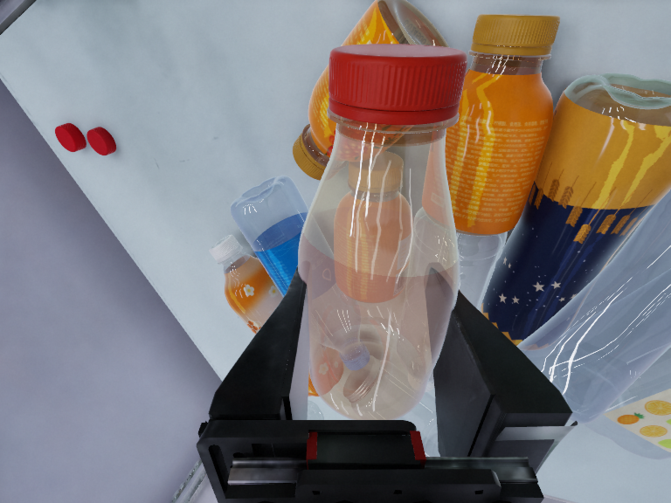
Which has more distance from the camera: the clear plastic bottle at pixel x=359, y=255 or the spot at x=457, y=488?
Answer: clear plastic bottle at pixel x=359, y=255
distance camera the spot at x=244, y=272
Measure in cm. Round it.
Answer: 38
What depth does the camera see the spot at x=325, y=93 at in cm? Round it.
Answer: 22
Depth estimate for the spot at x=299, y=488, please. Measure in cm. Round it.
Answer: 9
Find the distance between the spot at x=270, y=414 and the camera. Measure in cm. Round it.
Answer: 10
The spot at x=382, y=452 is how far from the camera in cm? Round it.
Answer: 9
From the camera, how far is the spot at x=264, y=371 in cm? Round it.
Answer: 11
